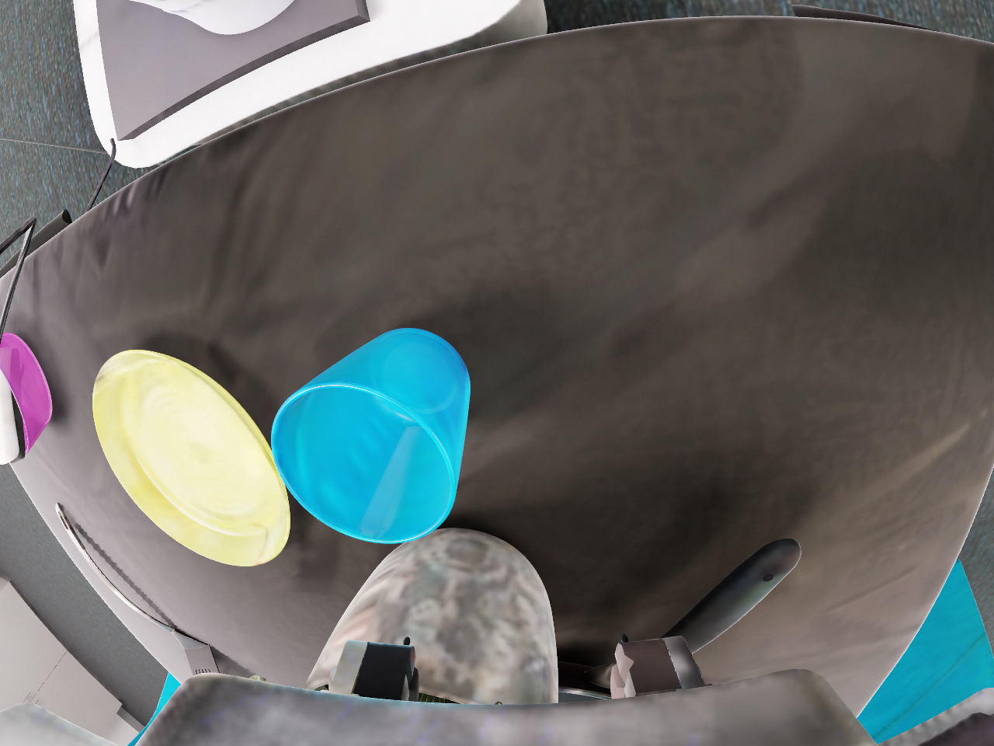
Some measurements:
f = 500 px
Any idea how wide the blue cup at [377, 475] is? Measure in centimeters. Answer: 7.3 cm
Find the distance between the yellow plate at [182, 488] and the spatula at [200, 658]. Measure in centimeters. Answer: 32.7 cm
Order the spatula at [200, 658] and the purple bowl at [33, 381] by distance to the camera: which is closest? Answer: The purple bowl
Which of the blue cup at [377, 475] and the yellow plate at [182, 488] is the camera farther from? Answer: The yellow plate
